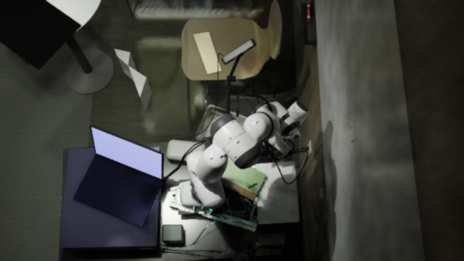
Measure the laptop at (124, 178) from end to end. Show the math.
Actual span ≈ 35.6 cm
Edge pixels: (89, 165), (158, 192)
Span in the image = √((158 − 89)² + (192 − 165)²) = 74 px
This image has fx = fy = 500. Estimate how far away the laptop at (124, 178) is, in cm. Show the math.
Depth = focal length × actual span ÷ span in the image = 500 × 35.6 ÷ 74 = 240.5 cm
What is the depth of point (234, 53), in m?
2.285
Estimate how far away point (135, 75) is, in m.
3.446
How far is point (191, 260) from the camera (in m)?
2.389
